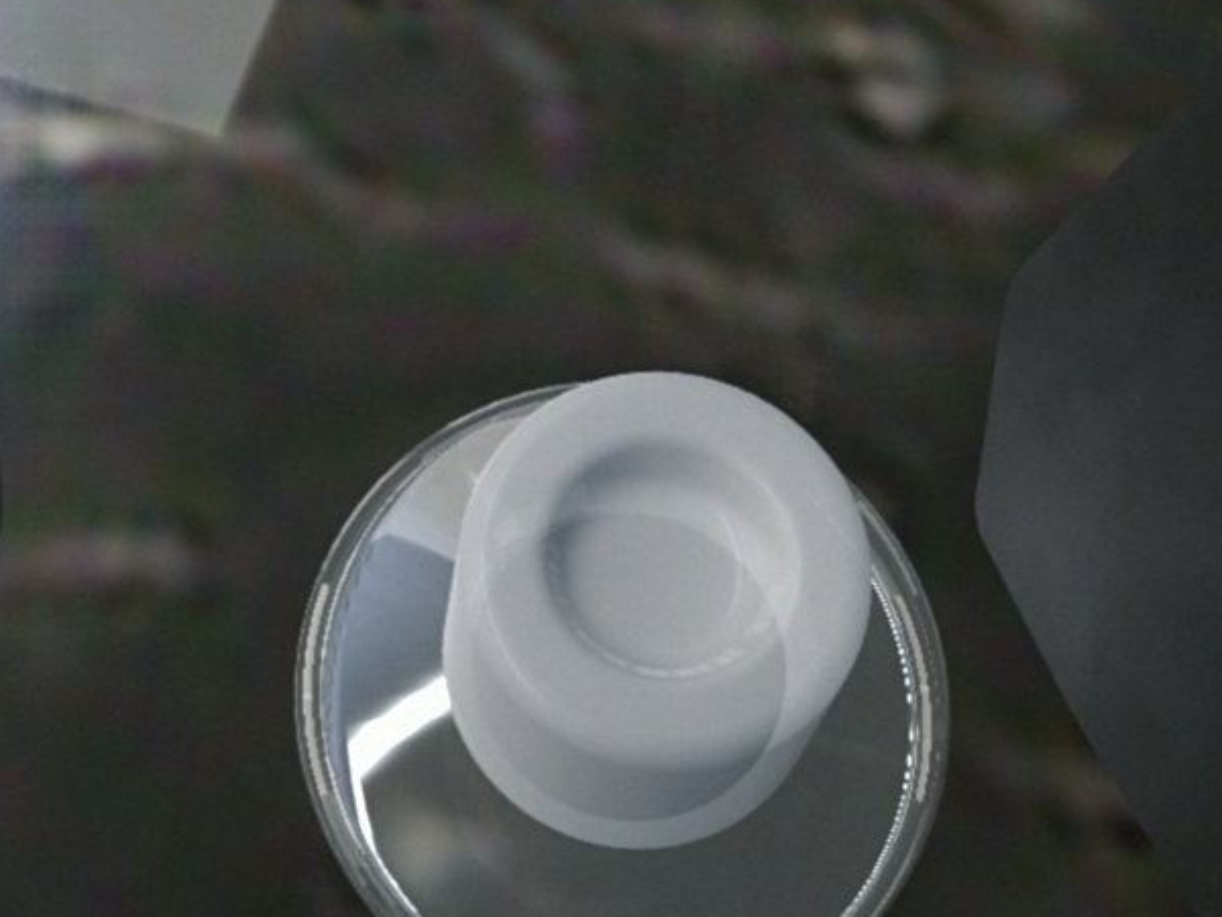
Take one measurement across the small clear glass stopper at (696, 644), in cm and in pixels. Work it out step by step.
Actual span ~ 3.7 cm
Edges: (299, 644), (940, 644)
Apparent span = 940 - 299 = 641 px
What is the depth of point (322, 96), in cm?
13.1
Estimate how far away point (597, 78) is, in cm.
13.1
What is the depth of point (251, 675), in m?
0.114
